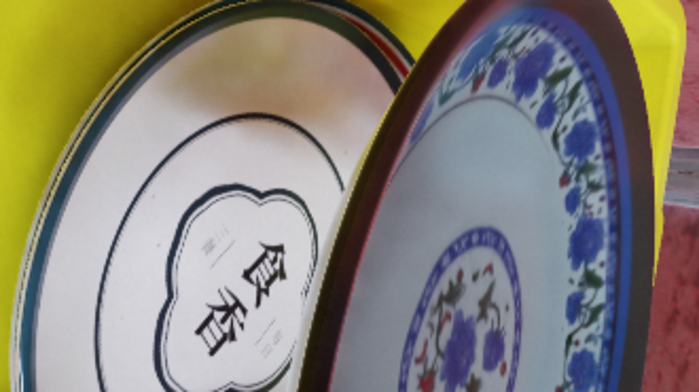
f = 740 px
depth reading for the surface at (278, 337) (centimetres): 25.6
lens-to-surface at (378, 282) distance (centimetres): 11.9
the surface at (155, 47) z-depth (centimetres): 18.0
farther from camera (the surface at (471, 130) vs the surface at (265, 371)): surface at (265, 371)
